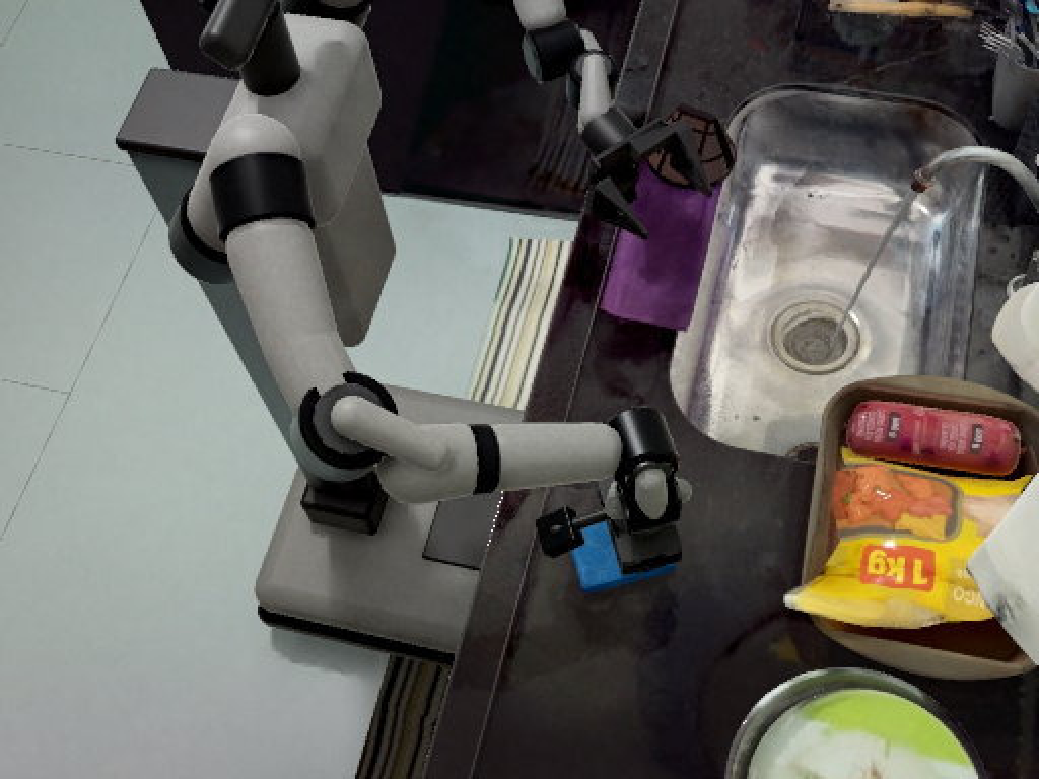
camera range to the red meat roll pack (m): 1.4
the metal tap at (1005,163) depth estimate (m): 1.3
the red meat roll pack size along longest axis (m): 0.2
